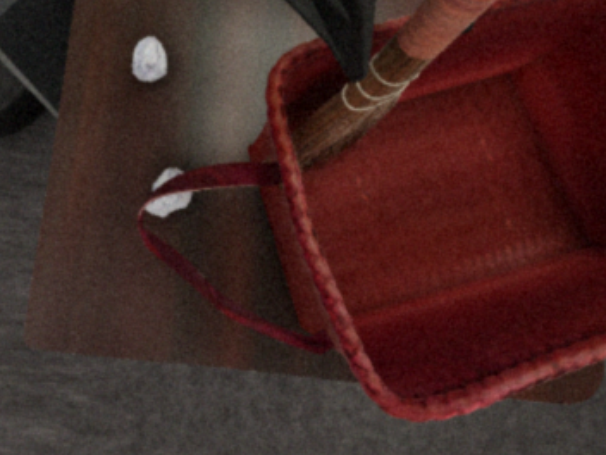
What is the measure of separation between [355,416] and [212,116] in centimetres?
103.4

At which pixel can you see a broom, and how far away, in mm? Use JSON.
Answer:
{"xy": [424, 38], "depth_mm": 237}

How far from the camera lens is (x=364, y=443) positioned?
1259 mm

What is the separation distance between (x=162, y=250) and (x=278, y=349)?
0.819 ft

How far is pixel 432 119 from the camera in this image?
51.9 centimetres

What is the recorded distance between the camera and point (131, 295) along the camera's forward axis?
40.7 cm

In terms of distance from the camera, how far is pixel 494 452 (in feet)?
4.503

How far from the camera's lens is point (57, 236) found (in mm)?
381

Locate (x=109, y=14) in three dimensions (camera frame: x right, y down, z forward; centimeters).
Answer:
(-23.0, -25.2, 40.1)

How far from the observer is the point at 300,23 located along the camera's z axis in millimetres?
476

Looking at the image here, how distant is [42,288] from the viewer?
0.376 meters

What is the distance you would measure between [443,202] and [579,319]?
0.170 metres

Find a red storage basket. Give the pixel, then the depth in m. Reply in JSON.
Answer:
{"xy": [496, 268], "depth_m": 0.533}

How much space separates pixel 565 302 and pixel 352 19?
0.999 ft

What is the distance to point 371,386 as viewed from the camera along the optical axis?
294 millimetres

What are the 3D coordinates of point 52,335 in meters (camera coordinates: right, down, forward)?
(-0.263, 0.110, 0.380)
